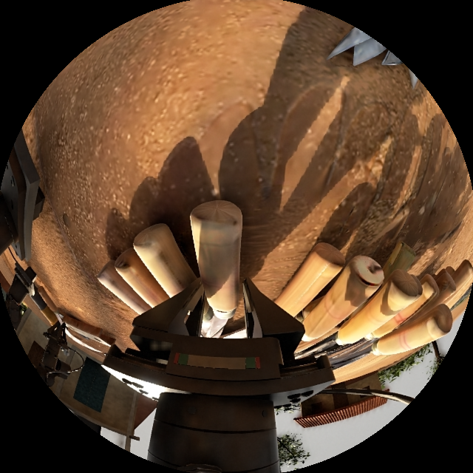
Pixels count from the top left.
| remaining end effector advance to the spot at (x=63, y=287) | 0.05m |
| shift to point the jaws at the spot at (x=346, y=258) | Right by 0.12m, up by 0.02m |
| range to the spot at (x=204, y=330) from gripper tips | 0.11m |
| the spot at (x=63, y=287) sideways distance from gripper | Left by 0.41m |
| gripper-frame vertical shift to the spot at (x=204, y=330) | Down by 0.10m |
